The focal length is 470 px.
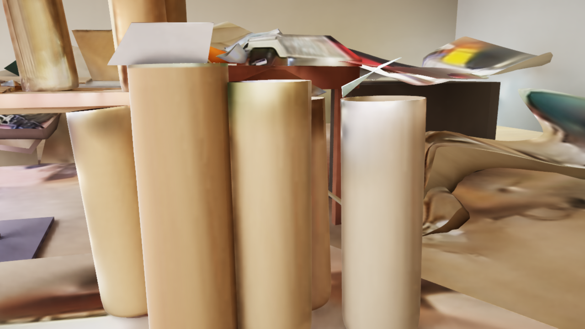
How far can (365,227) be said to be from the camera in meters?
0.631

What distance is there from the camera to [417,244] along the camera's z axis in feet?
2.124

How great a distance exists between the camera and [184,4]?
112.9cm

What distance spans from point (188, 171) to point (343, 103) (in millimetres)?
226

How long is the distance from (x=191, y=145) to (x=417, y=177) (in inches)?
11.68

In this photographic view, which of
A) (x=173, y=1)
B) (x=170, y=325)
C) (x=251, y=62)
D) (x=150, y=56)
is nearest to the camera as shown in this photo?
(x=150, y=56)

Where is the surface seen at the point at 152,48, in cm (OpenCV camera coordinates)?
(-15.5, -12.8, 51.9)

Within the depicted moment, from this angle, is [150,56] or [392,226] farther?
[392,226]

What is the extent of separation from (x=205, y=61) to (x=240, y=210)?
0.618ft

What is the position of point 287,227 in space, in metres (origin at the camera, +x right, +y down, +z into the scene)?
(-0.006, 0.080, 0.597)

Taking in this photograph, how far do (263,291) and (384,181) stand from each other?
0.212 m

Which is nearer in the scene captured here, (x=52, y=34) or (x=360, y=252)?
(x=360, y=252)

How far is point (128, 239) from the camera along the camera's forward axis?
2.296 ft

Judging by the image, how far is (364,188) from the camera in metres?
0.620

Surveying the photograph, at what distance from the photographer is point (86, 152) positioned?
676 millimetres

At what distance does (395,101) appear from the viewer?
0.588m

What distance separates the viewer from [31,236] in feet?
7.345
